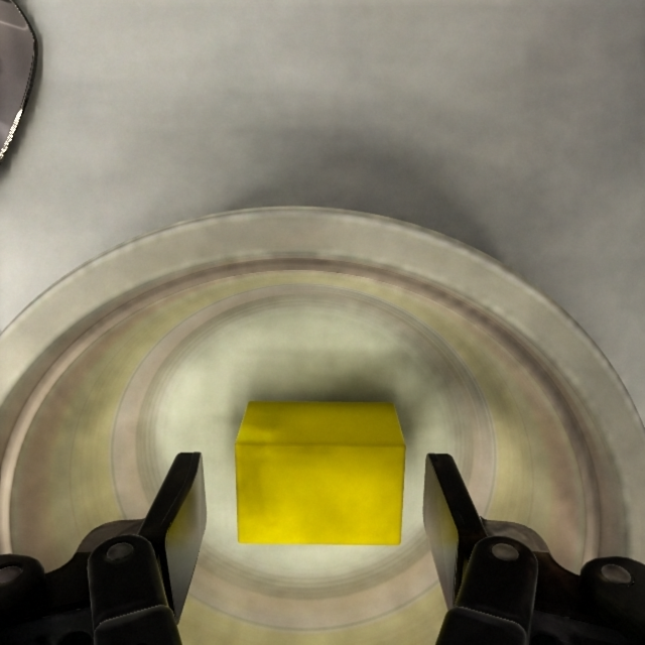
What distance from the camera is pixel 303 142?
0.528ft

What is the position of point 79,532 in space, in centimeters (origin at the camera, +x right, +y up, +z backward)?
(-6.5, -5.6, -15.9)

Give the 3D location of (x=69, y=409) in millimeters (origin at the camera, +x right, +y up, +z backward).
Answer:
(-60, -21, -142)

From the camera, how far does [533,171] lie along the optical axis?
16.3 cm

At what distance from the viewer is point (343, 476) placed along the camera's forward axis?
0.506 ft

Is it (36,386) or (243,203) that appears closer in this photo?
(36,386)

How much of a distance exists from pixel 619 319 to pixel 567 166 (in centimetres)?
4.7

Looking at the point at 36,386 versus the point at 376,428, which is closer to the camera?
the point at 36,386

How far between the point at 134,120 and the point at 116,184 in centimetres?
1.8

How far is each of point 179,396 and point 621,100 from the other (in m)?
0.15

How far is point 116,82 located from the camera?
0.515ft

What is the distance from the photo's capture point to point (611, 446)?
0.12 metres

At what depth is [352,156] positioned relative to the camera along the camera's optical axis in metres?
0.16

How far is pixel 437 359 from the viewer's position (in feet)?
0.56

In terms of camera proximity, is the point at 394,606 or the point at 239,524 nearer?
the point at 239,524

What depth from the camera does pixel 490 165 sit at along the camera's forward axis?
162 millimetres

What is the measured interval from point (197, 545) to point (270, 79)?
4.74 inches

